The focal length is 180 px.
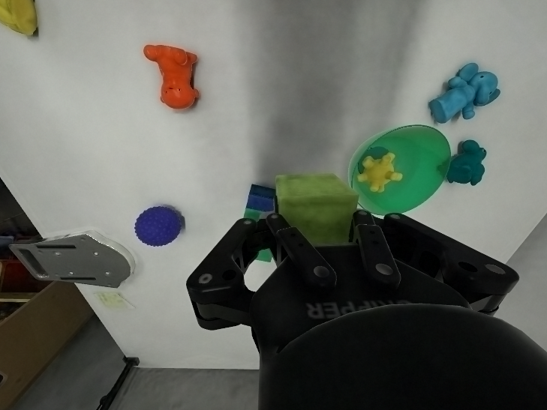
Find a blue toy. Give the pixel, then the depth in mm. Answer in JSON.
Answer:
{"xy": [476, 94], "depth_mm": 291}

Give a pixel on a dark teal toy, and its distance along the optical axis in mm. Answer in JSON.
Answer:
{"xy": [467, 166], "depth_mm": 320}

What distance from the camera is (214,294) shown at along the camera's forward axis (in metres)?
0.07

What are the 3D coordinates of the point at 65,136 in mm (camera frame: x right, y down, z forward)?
(-398, -130, 339)

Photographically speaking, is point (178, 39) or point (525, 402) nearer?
point (525, 402)

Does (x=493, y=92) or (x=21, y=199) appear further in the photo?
(x=21, y=199)

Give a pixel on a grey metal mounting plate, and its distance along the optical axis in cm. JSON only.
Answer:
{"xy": [68, 264], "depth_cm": 46.5}

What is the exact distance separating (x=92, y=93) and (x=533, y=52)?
0.72 m

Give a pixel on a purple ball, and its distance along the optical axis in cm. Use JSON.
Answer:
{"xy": [155, 228], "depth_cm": 35.3}

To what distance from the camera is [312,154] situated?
360 millimetres

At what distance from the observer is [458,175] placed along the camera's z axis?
13.63 inches

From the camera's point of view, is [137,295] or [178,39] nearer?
[178,39]

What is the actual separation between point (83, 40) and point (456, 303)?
1.669ft

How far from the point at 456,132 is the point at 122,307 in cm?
97.3

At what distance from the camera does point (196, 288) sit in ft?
0.24

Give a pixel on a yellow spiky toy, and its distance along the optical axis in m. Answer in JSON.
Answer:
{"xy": [383, 175], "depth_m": 0.319}

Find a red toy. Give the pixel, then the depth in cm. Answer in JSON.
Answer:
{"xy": [173, 67], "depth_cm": 26.2}

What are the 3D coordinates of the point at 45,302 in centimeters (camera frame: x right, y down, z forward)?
(-91.9, 39.3, 72.0)

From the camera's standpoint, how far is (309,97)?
1.032ft

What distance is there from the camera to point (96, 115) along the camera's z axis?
0.32 meters

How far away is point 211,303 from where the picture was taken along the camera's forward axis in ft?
0.25

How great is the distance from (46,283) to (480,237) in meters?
1.90

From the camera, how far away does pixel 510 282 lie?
73mm
